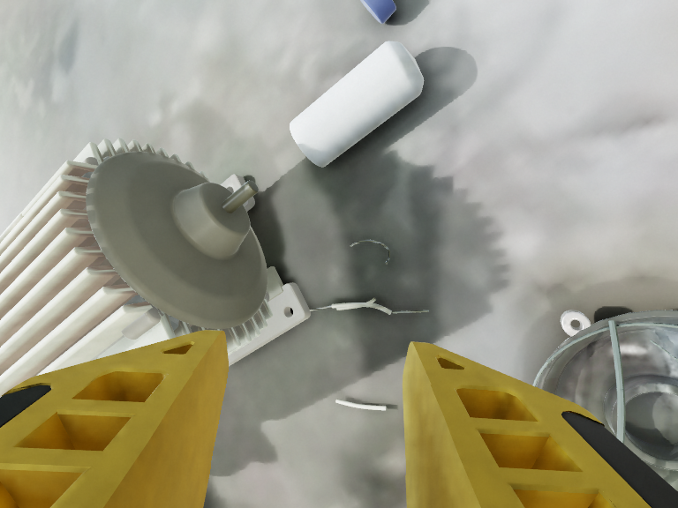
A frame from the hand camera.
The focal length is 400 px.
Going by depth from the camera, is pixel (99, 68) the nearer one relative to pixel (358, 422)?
Nope
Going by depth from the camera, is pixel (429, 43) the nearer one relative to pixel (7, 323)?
Nope
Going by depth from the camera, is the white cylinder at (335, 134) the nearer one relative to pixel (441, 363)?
Nope
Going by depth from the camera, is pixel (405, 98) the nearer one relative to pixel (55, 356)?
Nope
